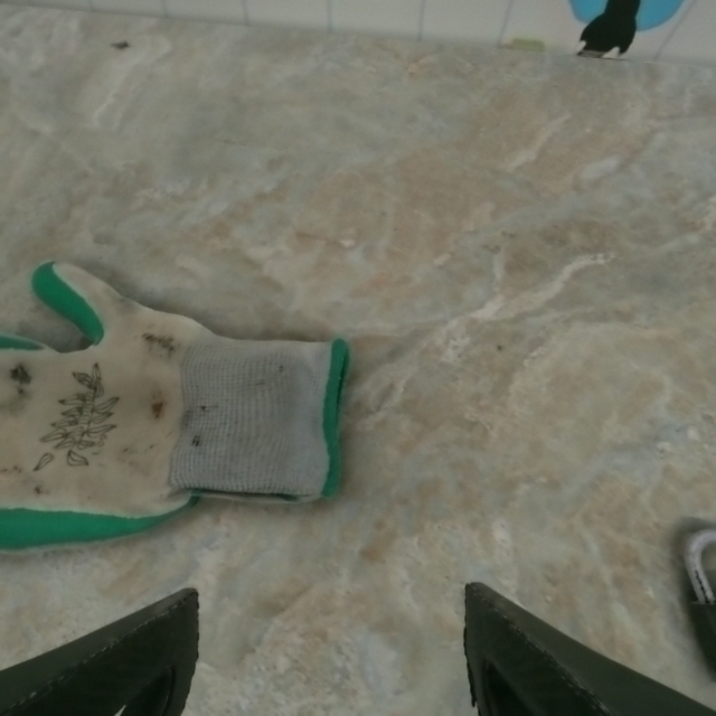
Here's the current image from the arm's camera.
Query: I want to know how far the work glove seen at (x=232, y=417) is from the camera. In metres, please.
Result: 0.165 m.
Query: Tell me which of pixel (x=225, y=254) and the black padlock seen at (x=708, y=608) is more distant from the lens.
Result: Pixel (x=225, y=254).
Query: Who's farther from the camera here, pixel (x=540, y=472) or pixel (x=679, y=16)?
Result: Pixel (x=679, y=16).
Query: Range to pixel (x=405, y=506) in metres?
Result: 0.167 m.
Query: Calculate the distance from pixel (x=392, y=495) to pixel (x=679, y=16). In metres, please.
Result: 0.428 m.
Query: What is the depth value of pixel (x=360, y=492) in metres?
Result: 0.169 m.
